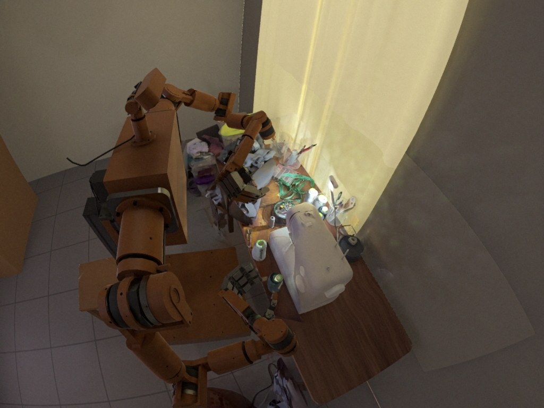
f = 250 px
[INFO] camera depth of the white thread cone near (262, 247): 99.3 centimeters
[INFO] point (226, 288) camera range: 82.0 centimeters
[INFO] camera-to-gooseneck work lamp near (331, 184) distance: 111.3 centimeters
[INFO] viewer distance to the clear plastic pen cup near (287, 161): 144.2 centimeters
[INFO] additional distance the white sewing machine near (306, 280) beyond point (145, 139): 20.6 centimeters
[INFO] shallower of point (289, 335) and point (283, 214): point (289, 335)
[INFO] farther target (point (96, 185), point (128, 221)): point (96, 185)
